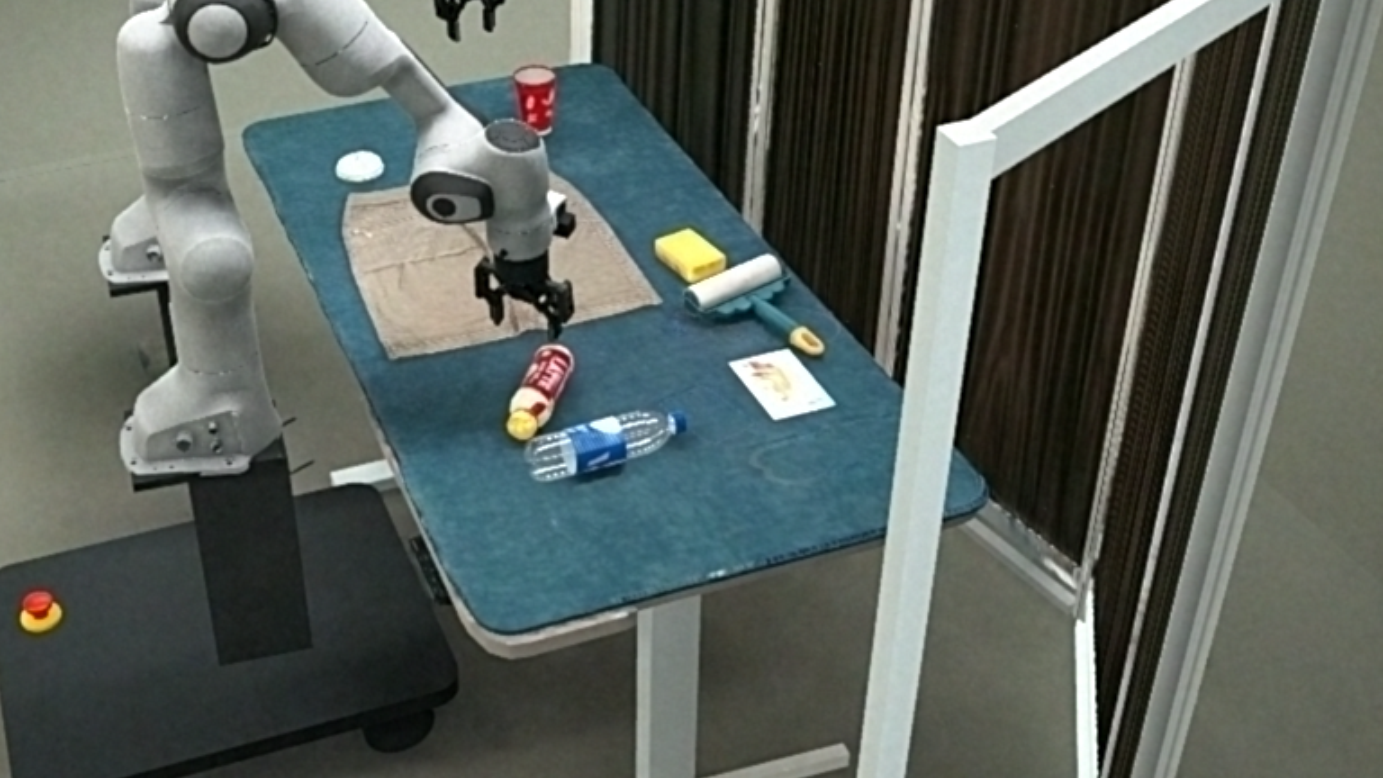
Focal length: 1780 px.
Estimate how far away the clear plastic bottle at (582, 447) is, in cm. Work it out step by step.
Physical size ≈ 20.8 cm
Edge pixels: (529, 462), (673, 424)
Size in pixels = √((673 - 529)² + (462 - 424)²) = 149 px
Depth = focal length × physical size / size in pixels = 1780 × 20.8 / 149 = 248.5 cm
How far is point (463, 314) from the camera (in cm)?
272.0
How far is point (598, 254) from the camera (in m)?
2.84
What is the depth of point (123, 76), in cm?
214.6
